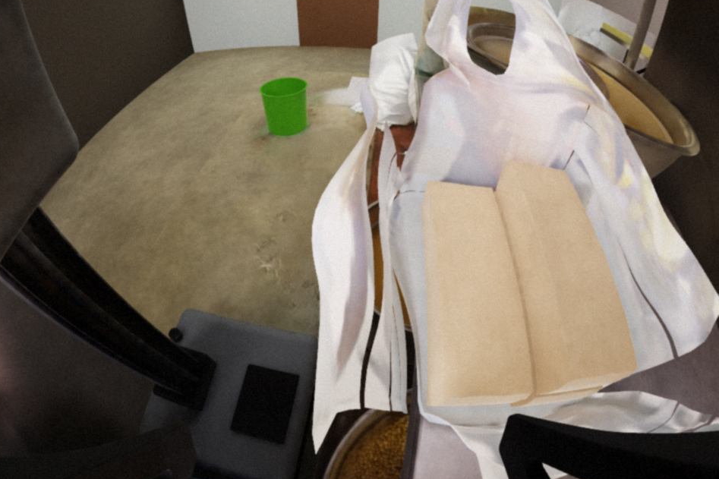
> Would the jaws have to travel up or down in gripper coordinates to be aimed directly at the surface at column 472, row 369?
Down
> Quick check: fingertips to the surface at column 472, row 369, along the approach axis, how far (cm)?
12.3 cm
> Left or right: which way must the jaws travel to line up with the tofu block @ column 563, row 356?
Right
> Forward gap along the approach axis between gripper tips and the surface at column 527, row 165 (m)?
0.212 m
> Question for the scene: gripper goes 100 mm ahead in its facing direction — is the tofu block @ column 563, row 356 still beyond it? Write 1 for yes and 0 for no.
0
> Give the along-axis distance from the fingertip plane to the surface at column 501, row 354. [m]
0.128 m
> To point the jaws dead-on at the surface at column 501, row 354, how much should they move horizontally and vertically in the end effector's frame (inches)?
Right by 4.8 in, down by 1.6 in
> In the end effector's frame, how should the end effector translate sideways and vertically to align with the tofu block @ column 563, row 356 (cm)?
Right by 15.0 cm, down by 3.0 cm
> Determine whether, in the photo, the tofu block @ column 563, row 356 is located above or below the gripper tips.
Above
